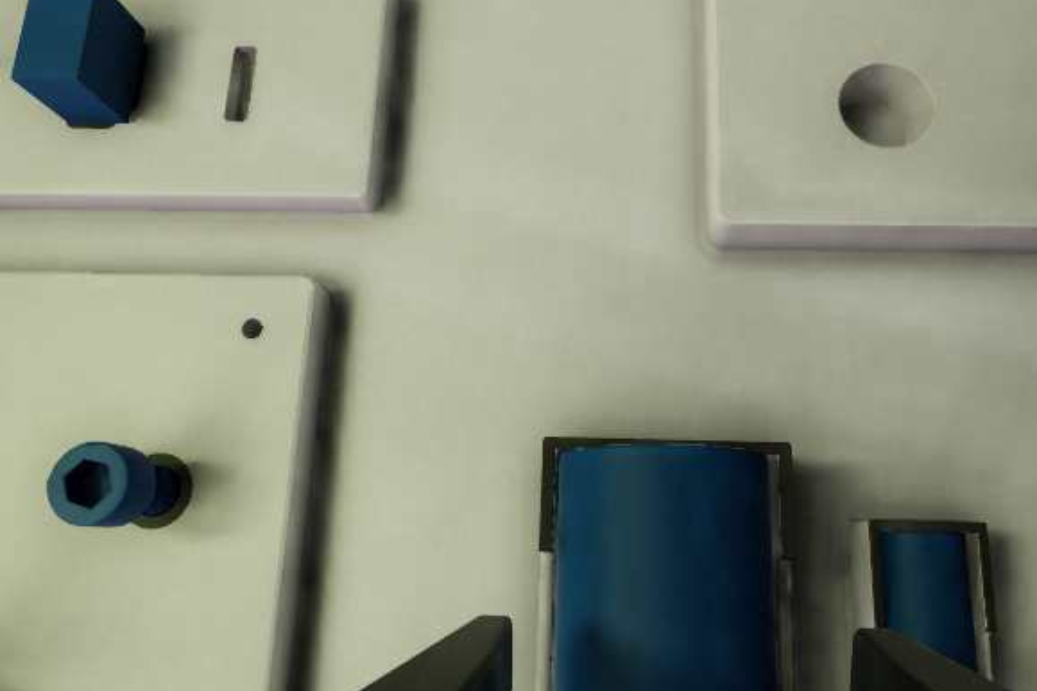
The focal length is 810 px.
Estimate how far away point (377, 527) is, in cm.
14.5
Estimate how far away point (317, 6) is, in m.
0.16
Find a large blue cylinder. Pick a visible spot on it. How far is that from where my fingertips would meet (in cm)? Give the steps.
Where the fingertips would meet: pixel (679, 664), depth ≈ 10.2 cm
Large blue cylinder: pixel (679, 566), depth ≈ 10.9 cm
Forward = object depth - fingertip depth = 10.9 - 10.2 = 0.7 cm
Right of the fingertips ≈ 0.1 cm
Down from the fingertips ≈ -1.0 cm
Distance = √(forward² + right² + down²) = √(0.7² + 0.1² + (-1.0)²) = 1.2 cm
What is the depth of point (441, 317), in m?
0.15
